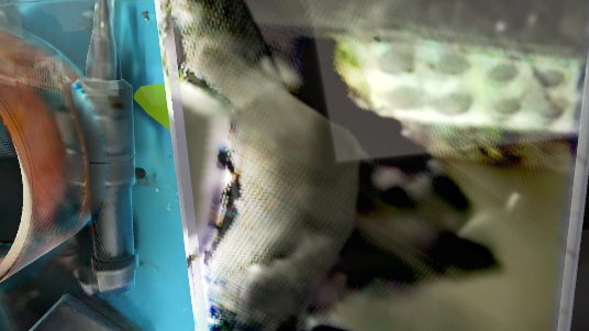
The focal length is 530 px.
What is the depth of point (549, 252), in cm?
9.6
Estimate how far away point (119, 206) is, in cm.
18.3
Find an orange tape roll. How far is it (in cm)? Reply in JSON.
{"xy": [31, 118], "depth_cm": 14.8}
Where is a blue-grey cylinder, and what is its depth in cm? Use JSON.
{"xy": [112, 194], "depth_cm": 18.0}
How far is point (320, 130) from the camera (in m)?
0.09
